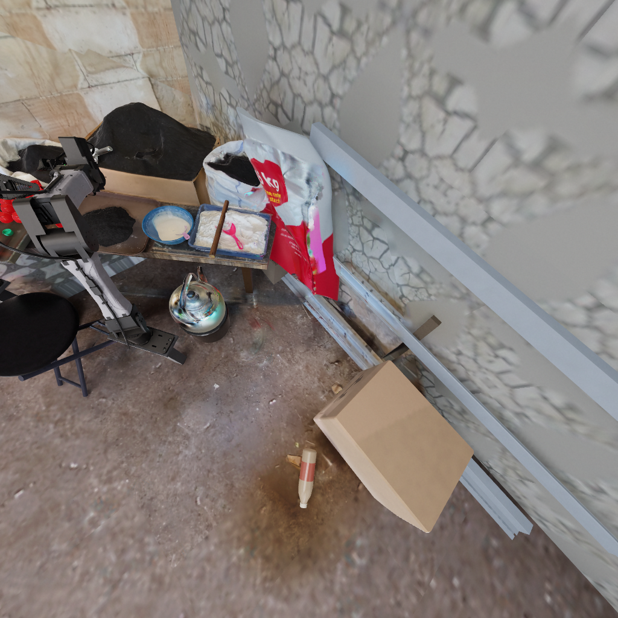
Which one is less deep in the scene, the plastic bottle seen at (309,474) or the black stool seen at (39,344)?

the black stool

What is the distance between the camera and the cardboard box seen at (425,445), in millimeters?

807 millimeters

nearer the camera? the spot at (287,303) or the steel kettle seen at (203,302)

the steel kettle seen at (203,302)

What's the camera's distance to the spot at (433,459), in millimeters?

793 millimeters

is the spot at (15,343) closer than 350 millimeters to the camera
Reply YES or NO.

NO

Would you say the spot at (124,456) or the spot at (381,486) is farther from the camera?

the spot at (124,456)

